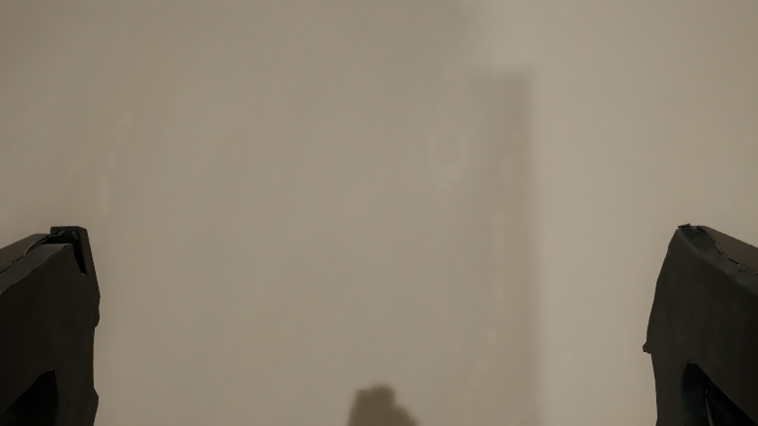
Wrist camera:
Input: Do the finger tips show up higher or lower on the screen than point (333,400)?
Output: higher
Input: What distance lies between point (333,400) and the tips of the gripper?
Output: 66 millimeters
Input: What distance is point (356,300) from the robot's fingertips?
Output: 57 millimeters
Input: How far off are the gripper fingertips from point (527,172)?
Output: 57 millimeters
